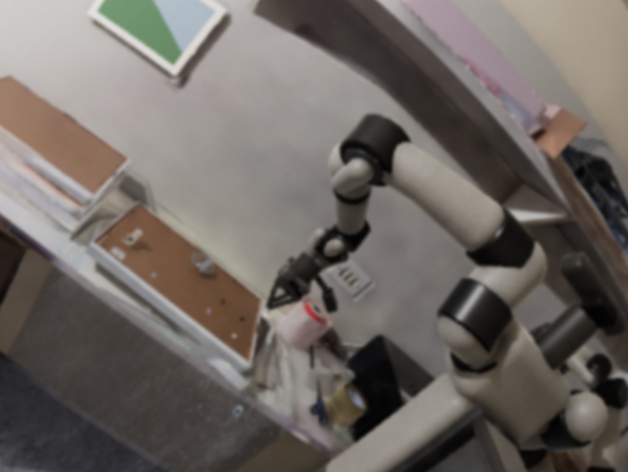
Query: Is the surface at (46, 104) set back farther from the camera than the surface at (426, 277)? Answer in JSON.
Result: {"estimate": false}
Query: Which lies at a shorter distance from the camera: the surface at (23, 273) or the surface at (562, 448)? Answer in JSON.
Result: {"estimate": "surface at (562, 448)"}
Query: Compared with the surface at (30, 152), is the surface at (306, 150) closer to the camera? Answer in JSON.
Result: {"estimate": false}
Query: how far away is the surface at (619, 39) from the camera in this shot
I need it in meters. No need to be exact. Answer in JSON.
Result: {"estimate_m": 1.3}
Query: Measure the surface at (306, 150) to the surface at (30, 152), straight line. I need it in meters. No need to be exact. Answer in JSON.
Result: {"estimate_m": 0.7}
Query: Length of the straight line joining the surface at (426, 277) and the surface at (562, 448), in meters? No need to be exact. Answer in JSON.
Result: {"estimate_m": 0.8}
